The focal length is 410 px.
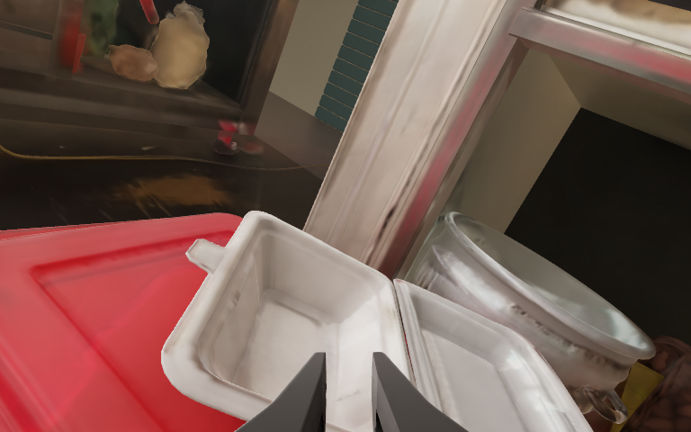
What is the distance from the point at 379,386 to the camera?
0.088 m

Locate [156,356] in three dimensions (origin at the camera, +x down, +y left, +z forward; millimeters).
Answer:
(71, 95, 209)

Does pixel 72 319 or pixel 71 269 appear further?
pixel 71 269

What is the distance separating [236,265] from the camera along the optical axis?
0.220 metres

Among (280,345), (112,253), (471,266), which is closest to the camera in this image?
(280,345)

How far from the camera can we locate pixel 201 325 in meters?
0.171

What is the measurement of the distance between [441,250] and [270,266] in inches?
9.45

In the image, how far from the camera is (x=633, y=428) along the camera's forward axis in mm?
544

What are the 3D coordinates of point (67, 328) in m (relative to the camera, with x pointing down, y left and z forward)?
(0.054, 0.133, 0.199)

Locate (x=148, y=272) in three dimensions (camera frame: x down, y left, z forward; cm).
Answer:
(3.6, 12.6, 26.4)

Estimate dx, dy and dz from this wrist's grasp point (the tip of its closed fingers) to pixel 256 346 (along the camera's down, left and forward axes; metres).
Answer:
(0.031, 0.050, 0.120)

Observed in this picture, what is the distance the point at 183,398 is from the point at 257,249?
0.095m

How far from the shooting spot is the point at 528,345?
1.085 ft

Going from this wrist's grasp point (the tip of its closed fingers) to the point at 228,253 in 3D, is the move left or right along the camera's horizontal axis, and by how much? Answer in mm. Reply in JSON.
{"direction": "left", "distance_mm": 65}

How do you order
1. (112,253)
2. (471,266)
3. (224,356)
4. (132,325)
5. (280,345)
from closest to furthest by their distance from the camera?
(224,356), (132,325), (280,345), (112,253), (471,266)

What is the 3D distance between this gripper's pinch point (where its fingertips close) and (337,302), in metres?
0.185

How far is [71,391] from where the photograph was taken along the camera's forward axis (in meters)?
0.172

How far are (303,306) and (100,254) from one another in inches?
5.21

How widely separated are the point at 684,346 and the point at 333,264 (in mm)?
592

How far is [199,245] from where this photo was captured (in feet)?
0.719

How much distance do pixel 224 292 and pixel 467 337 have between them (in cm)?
20.5

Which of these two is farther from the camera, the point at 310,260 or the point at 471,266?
the point at 471,266

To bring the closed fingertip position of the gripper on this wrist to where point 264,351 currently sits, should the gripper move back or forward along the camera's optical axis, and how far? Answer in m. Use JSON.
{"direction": "forward", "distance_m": 0.121}

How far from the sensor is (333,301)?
0.963 feet

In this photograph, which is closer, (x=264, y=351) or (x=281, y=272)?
(x=264, y=351)

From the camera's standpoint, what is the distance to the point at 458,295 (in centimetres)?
41.9

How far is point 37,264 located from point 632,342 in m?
0.553
